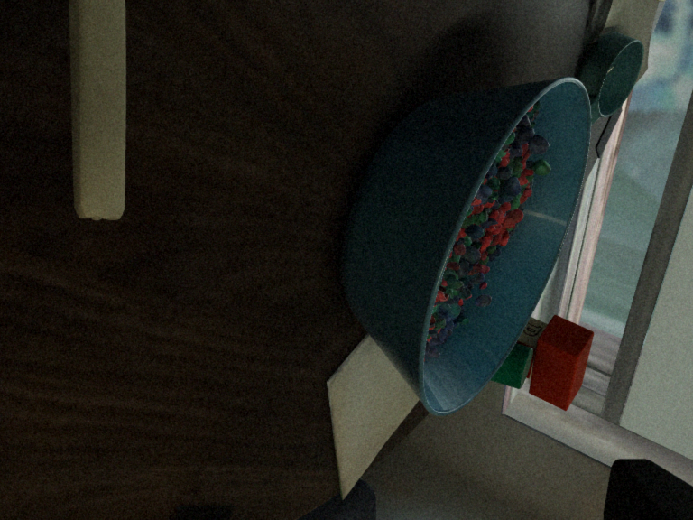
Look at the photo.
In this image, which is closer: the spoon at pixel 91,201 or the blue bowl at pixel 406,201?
I'd say the spoon.
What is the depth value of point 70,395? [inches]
Somewhere near 10.9 inches.
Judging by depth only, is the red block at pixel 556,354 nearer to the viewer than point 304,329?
No
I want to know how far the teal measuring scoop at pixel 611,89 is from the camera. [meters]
Approximately 0.623 meters.
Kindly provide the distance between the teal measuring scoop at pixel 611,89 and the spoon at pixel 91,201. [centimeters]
Approximately 54.4 centimeters.
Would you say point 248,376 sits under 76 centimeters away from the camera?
Yes
